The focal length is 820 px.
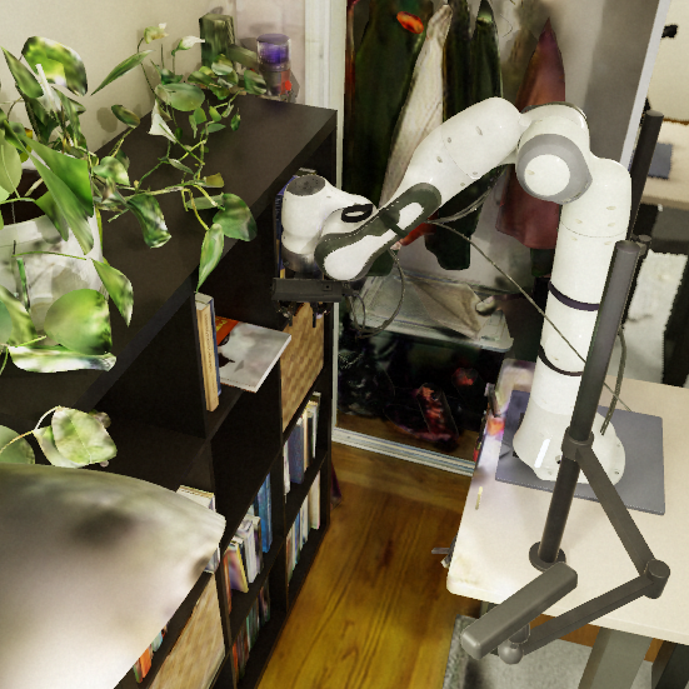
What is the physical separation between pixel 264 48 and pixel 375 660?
1715 millimetres

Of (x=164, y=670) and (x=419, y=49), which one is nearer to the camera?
(x=164, y=670)

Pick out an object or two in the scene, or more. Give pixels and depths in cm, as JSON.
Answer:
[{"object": "green trailing plant", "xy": [16, 290], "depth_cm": 110.1}]

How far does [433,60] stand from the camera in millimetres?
2264

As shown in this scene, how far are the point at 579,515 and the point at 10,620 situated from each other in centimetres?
124.5

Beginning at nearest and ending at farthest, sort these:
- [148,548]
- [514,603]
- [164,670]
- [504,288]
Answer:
[148,548] → [514,603] → [164,670] → [504,288]

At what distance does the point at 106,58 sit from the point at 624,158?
1.304m

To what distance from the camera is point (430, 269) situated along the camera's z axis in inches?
131.81

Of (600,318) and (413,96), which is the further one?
(413,96)

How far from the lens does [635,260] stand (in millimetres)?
1114

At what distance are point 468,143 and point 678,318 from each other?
51.84 inches

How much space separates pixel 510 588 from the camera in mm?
1482

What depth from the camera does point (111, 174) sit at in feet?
4.065

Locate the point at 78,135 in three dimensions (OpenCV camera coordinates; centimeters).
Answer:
(-38.9, -30.5, 120.1)

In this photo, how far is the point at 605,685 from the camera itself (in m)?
1.694

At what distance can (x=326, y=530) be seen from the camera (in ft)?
9.091

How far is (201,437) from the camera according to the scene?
156.6cm

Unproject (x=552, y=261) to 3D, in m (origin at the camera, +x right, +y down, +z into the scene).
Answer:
(0.733, -0.292, 2.888)
